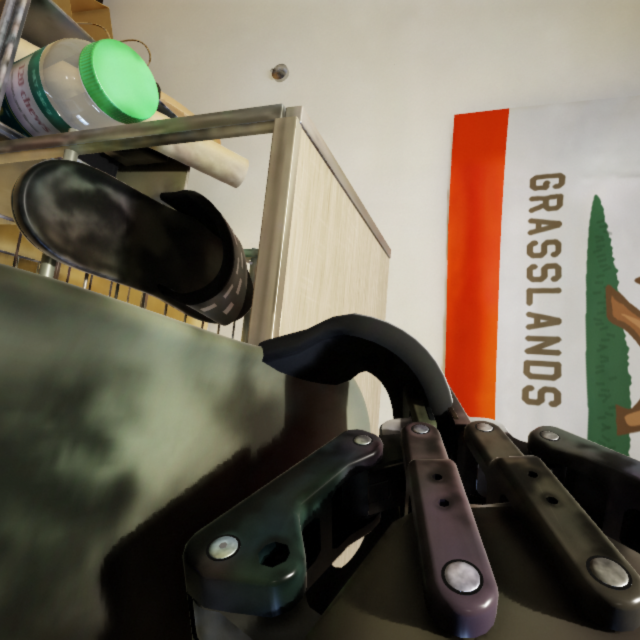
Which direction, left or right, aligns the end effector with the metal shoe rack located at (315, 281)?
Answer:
Compared with the jaws, the metal shoe rack located at (315, 281) is off to the left.
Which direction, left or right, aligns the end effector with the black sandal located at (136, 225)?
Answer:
Compared with the jaws, the black sandal located at (136, 225) is off to the left.
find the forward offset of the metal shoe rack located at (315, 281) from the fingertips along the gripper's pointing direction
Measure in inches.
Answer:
The fingertips would come level with the metal shoe rack located at (315, 281) after a forward move of 6.2 in.
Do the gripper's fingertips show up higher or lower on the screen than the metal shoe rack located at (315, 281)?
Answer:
In the frame, the gripper's fingertips appear lower than the metal shoe rack located at (315, 281).
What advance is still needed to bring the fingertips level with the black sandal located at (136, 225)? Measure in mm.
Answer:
The fingertips would come level with the black sandal located at (136, 225) after a forward move of 248 mm.
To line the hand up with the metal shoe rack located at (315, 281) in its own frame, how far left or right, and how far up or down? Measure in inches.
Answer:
In the gripper's own frame, pointing the fingers straight at the metal shoe rack located at (315, 281) calls for a shift of 2.4 in left and 1.2 in up.
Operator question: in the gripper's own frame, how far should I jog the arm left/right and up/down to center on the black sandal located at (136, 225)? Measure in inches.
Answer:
The in-plane displacement from the gripper axis to the black sandal located at (136, 225) amounts to 9.3 in left and 2.9 in up.
